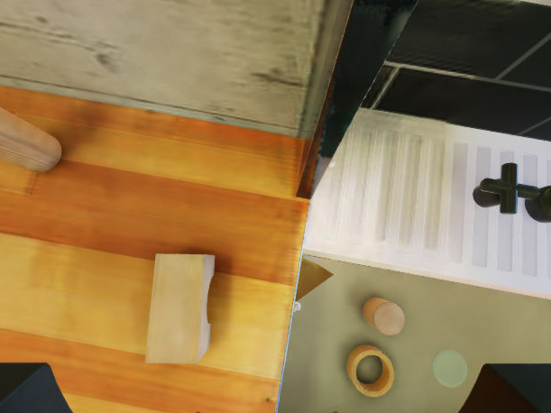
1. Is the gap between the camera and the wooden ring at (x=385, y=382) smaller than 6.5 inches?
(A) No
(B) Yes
(A)
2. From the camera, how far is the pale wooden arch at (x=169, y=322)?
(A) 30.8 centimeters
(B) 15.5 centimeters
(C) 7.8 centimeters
(B)
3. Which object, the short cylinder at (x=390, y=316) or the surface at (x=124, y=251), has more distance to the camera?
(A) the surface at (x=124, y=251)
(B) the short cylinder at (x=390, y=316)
(B)
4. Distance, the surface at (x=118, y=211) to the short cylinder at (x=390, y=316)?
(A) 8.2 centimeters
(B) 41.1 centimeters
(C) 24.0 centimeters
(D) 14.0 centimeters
(C)
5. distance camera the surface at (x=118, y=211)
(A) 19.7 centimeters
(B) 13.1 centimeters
(A)
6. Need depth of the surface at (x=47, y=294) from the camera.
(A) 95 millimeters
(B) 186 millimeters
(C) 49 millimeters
(B)
